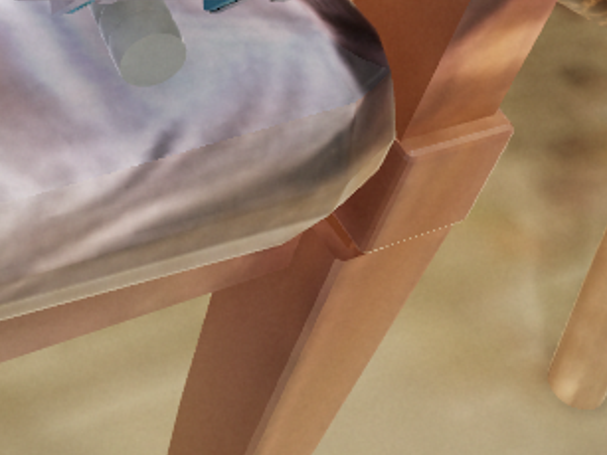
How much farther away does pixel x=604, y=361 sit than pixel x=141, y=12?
0.579 meters
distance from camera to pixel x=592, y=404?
1.237 meters
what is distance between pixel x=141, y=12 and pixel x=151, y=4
0.007 meters
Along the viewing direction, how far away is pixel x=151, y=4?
0.647 meters
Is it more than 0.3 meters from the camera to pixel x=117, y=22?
yes
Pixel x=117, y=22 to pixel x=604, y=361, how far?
0.654 meters
